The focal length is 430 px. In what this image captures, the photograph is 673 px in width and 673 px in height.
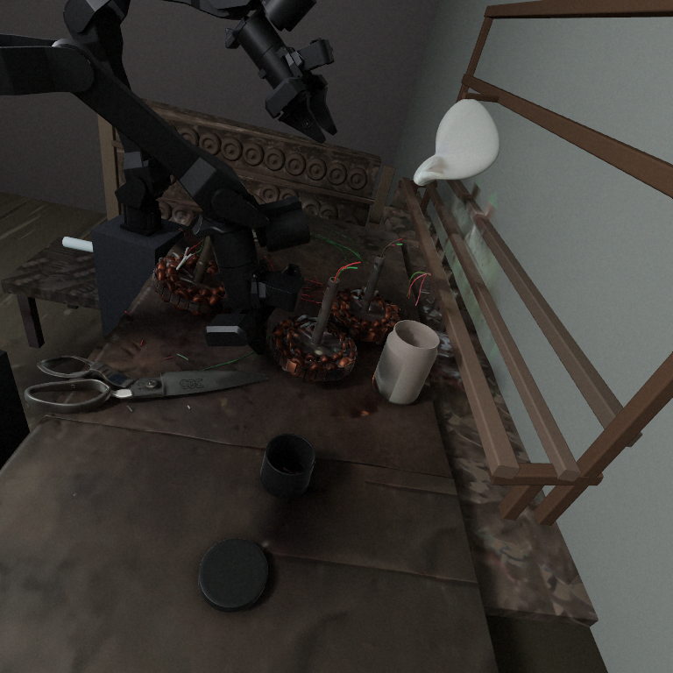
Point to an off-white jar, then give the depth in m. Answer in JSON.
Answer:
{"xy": [398, 368], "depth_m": 0.622}

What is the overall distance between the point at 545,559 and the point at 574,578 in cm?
3.6

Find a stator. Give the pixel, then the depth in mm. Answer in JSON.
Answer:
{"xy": [311, 348], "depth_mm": 658}

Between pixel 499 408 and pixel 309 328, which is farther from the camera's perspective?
pixel 499 408

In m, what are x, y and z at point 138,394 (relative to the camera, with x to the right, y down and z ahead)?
(-0.252, 0.074, 0.551)

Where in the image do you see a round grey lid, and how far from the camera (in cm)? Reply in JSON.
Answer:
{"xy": [228, 568], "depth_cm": 40.7}

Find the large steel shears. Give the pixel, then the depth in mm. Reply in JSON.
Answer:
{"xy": [185, 385], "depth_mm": 587}

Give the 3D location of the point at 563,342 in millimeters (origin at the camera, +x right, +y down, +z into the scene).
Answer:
(317, 8, 603)

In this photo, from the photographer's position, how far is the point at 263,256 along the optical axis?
3.108 feet

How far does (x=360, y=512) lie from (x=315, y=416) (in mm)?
151

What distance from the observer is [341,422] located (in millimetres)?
607

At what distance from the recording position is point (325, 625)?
0.398m

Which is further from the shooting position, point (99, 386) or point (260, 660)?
point (99, 386)

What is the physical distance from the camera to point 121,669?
1.112 ft

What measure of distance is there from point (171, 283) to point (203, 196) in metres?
0.214

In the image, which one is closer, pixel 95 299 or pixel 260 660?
pixel 260 660

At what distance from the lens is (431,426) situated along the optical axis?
0.642m

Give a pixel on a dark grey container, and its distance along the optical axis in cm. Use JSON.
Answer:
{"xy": [294, 453], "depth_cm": 52.8}

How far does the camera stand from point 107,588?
38.1 centimetres

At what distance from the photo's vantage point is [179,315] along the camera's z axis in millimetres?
719

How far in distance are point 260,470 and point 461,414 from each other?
366mm

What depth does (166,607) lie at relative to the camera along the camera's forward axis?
0.380 meters
